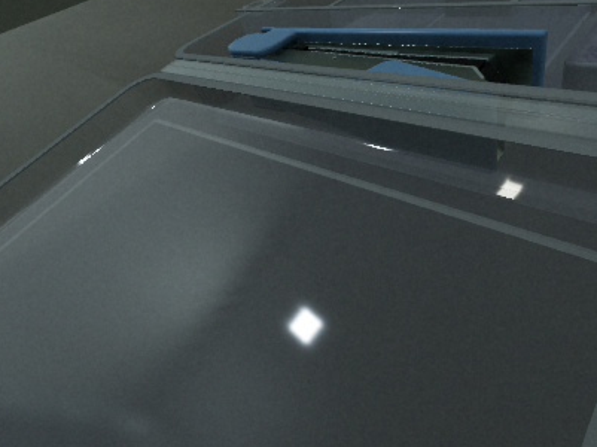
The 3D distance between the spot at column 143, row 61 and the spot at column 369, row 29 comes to 17.3 cm.
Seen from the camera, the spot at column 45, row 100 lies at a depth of 23.2 cm.
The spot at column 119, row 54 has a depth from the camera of 26.5 cm.
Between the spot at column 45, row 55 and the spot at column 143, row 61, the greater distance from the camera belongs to the spot at column 45, row 55.
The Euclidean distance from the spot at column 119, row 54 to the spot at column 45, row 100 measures 5.7 cm.
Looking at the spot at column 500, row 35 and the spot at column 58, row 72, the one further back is the spot at column 58, row 72.
